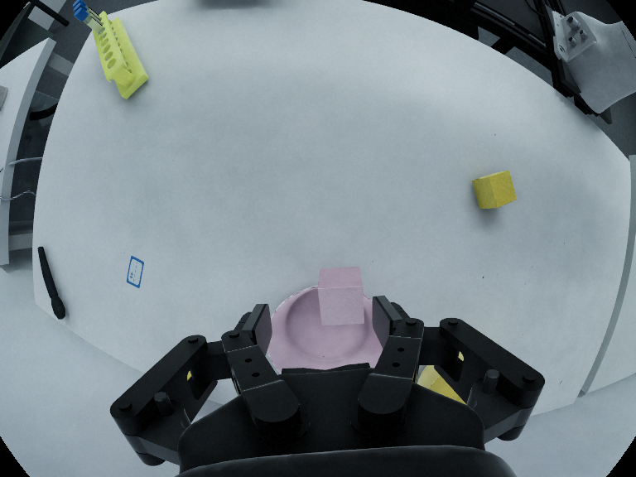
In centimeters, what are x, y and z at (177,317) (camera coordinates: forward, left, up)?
(27.7, 17.4, -9.8)

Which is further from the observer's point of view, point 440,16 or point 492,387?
point 440,16

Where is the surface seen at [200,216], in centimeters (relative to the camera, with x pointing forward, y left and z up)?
(26.7, 13.1, 2.5)

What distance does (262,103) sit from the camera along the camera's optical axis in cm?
25.7

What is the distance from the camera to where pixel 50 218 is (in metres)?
0.267

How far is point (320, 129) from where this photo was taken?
26.0 centimetres

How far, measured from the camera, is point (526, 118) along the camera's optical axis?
25.5 centimetres

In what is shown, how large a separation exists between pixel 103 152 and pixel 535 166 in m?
0.606

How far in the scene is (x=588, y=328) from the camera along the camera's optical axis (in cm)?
28.2

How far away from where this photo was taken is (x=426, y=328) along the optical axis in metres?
0.108

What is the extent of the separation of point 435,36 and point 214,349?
1.339 ft

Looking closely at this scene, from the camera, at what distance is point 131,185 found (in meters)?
0.264

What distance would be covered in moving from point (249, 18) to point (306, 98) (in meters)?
0.157

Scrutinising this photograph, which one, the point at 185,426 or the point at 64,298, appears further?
the point at 64,298

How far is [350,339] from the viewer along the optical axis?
0.900ft

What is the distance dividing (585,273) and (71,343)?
882 millimetres

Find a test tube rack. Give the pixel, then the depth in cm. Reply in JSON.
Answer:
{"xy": [121, 66], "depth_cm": 20.4}

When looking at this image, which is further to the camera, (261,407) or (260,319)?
(260,319)
